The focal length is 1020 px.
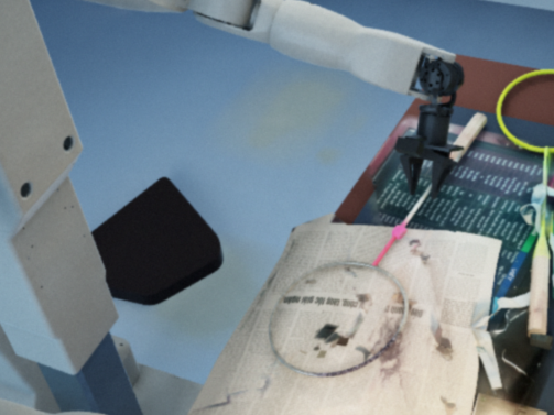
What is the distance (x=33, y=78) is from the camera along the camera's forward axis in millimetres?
1595

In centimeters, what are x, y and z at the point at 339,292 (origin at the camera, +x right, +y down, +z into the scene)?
(10.8, 14.6, 175.6)

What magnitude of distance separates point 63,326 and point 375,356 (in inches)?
24.76

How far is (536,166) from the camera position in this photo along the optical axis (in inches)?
75.89

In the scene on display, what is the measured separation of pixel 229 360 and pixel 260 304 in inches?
5.17

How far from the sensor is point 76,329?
1957 millimetres

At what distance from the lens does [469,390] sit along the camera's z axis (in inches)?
62.56

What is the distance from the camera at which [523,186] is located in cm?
189.5

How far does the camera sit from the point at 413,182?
189.3 centimetres

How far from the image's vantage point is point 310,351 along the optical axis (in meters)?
1.680

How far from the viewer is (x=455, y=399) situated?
5.180 ft

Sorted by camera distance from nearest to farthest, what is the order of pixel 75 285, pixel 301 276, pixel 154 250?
pixel 301 276 → pixel 75 285 → pixel 154 250

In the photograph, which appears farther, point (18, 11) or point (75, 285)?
point (75, 285)

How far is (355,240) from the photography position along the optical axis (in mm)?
1844

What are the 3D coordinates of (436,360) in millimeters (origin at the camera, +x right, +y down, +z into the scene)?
(253, 243, 1628)

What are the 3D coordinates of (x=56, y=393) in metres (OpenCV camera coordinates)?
(-0.465, 0.393, 2.145)

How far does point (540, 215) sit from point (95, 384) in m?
0.950

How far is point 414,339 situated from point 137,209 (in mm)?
1781

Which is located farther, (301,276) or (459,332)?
(301,276)

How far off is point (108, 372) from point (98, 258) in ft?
0.954

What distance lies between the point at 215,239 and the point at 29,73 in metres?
1.601

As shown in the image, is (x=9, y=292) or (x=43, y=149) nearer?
(x=43, y=149)

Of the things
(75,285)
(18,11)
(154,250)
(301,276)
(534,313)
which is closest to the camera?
(18,11)
